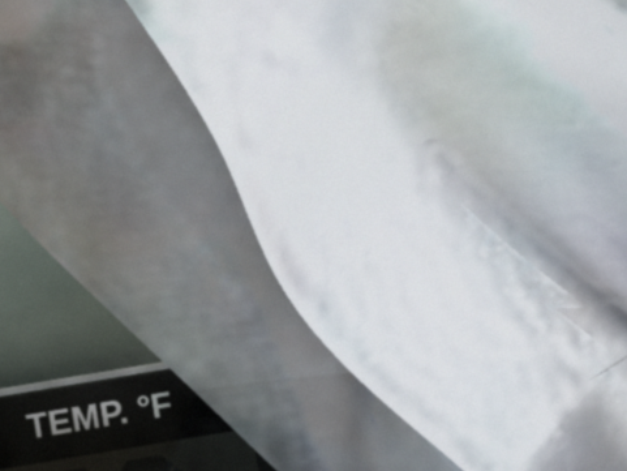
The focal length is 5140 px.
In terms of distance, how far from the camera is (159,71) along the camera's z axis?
0.578 m

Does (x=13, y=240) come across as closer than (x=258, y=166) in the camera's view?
No

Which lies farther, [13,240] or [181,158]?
[13,240]

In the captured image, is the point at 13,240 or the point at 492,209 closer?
the point at 492,209

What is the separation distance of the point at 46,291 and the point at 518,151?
0.168 m

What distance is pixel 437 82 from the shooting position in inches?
22.60

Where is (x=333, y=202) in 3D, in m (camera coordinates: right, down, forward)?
(0.002, -0.004, 0.571)

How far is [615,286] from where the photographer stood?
1.959 feet

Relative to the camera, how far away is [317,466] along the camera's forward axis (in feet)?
2.031

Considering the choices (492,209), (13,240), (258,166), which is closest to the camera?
(258,166)

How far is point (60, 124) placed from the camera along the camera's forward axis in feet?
1.926

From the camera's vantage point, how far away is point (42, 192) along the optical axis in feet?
1.951

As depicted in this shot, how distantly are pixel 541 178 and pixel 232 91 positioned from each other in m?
0.050

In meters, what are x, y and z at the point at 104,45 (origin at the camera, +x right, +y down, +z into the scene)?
(-0.023, -0.021, 0.578)

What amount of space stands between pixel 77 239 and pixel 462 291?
0.046 m

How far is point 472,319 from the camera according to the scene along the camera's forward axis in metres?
0.590

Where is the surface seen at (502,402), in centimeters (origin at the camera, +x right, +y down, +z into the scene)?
(2.2, 1.9, 59.1)

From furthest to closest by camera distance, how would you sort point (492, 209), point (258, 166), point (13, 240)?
1. point (13, 240)
2. point (492, 209)
3. point (258, 166)

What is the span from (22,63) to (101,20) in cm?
1.3

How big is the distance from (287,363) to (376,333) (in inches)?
1.23

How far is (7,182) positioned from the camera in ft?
1.952

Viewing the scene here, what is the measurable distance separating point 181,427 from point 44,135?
0.475 feet

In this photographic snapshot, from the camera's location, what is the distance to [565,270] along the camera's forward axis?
1.961ft
